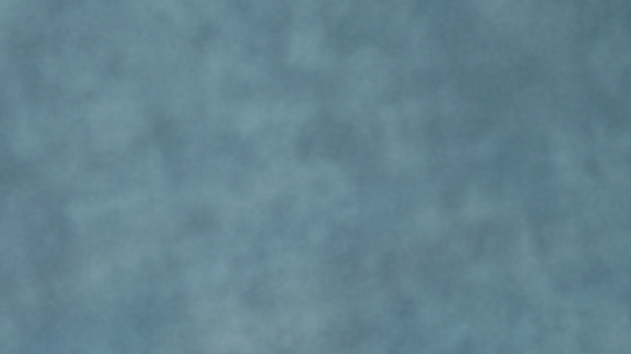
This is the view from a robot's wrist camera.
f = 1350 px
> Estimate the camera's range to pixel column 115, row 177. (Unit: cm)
35.2
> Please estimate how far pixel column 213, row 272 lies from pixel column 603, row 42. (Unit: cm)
11.9
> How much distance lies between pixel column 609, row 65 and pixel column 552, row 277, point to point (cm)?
5.9
